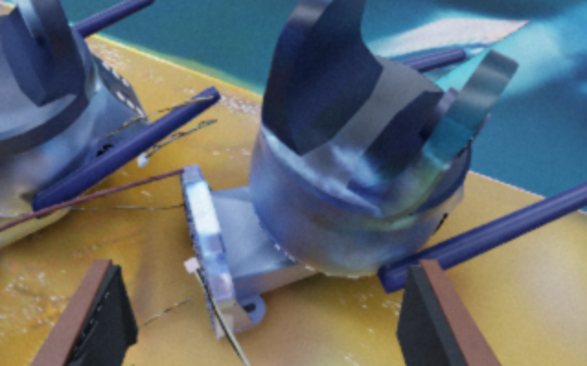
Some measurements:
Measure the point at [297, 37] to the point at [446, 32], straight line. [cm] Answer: I'd say 30.4 cm.
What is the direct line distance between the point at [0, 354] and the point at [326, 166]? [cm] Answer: Straight line: 24.2 cm.
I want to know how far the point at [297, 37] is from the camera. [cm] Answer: Looks like 17.3 cm.
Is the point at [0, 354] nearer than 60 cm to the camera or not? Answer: Yes.
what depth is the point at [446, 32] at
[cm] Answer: It's about 42.4 cm away.
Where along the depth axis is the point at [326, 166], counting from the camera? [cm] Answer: Depth: 20.3 cm.
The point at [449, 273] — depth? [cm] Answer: Maybe 31.7 cm.
